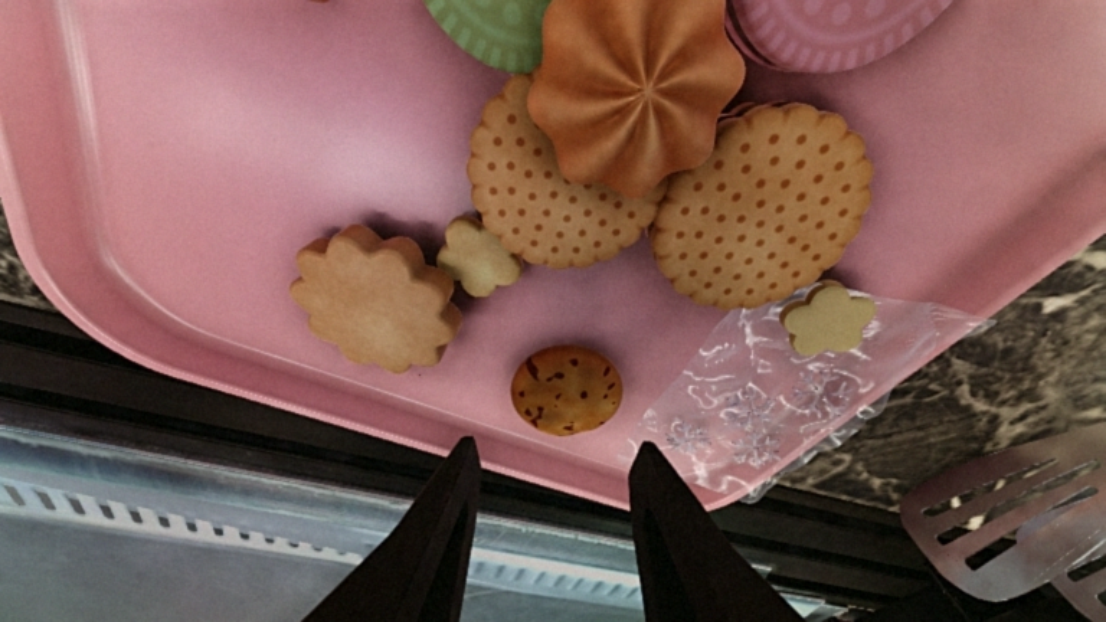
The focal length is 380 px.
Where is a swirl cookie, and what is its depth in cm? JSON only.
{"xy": [660, 94], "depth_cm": 5.8}
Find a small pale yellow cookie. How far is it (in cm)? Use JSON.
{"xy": [490, 259], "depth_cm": 9.4}
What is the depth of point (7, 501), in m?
0.161
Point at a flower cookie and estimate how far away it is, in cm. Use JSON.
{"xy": [343, 300], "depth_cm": 9.5}
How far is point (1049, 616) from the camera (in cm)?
16.8
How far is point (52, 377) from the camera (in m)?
0.127
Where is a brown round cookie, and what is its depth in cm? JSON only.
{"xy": [542, 386], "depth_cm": 11.2}
